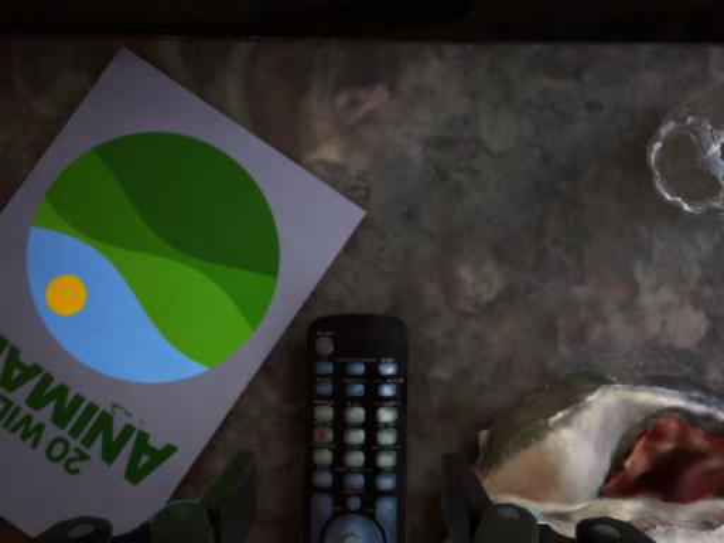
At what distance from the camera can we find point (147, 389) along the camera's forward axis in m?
0.206

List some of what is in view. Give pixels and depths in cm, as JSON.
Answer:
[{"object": "black remote control", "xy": [368, 440], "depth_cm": 18.1}]

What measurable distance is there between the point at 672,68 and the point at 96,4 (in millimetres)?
291

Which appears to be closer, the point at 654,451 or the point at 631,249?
the point at 654,451

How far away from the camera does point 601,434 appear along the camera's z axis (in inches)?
6.75

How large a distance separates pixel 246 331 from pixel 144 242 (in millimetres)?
69

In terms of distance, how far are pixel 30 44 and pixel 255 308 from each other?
183mm

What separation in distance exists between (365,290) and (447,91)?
11.4cm

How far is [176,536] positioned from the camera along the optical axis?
0.086 metres

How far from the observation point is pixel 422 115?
8.55 inches

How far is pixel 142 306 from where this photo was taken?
0.207 m

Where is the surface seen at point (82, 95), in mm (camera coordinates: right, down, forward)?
(-146, -92, 216)

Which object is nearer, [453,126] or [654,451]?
[654,451]

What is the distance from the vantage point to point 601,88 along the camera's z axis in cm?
21.8

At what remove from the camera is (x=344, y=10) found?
19.2 centimetres

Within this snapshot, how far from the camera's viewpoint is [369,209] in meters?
0.215

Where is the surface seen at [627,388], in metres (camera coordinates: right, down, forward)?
(0.112, 0.049, 0.175)
